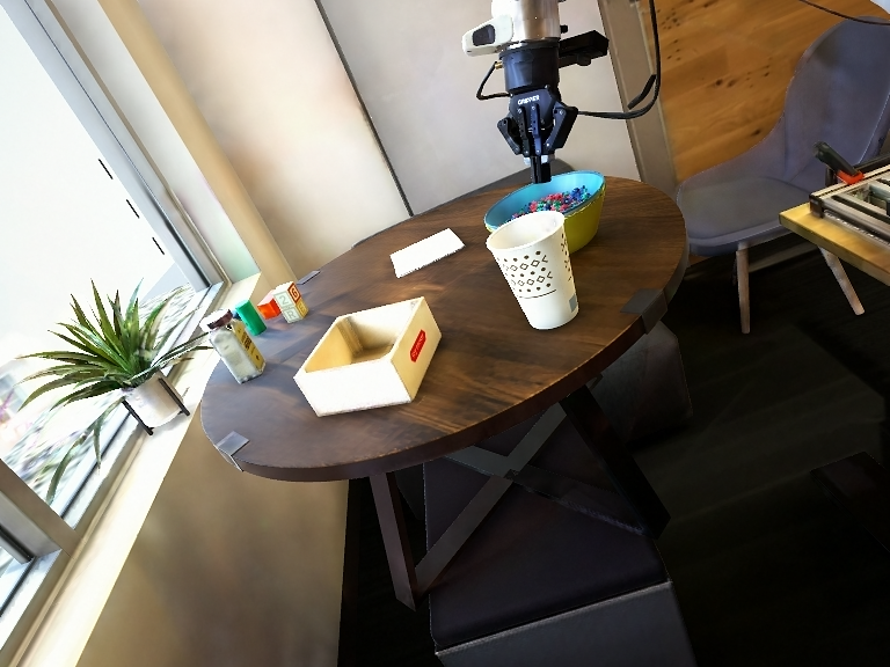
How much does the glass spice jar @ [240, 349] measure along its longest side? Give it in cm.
9.3 cm
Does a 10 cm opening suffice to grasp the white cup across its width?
Yes
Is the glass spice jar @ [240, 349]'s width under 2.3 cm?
No
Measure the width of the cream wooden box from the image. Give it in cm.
17.8 cm
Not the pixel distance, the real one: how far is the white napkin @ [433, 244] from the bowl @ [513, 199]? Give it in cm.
20.4 cm
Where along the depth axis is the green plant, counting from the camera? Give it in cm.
124.1 cm
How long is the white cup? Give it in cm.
13.3 cm
